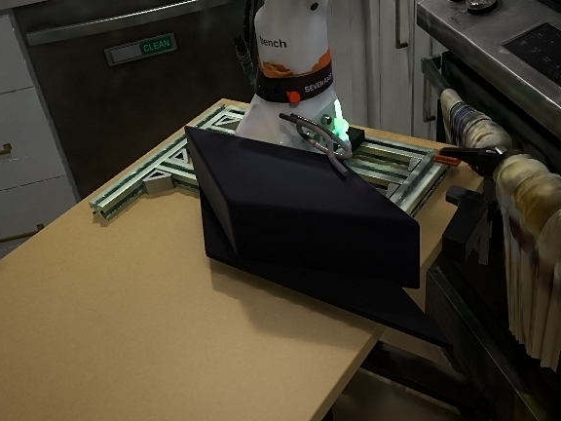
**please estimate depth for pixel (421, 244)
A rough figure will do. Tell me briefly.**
Its depth is about 97 cm.

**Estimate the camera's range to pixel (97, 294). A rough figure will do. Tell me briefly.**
Roughly 97 cm from the viewpoint.

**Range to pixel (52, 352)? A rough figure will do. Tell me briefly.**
I'd say 89 cm.

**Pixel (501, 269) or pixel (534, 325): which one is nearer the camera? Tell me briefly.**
Pixel (534, 325), it seems.

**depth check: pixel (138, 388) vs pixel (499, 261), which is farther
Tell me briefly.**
That would be pixel (499, 261).

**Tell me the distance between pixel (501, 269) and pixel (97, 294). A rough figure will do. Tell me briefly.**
Straight line: 77 cm.

